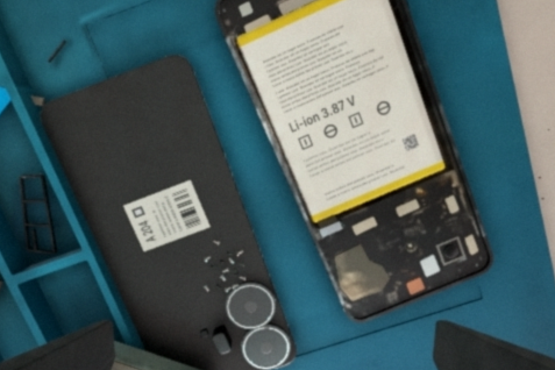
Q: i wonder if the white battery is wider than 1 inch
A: Yes.
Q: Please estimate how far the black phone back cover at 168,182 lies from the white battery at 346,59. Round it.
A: 4 inches.
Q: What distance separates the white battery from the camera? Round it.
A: 4 inches.
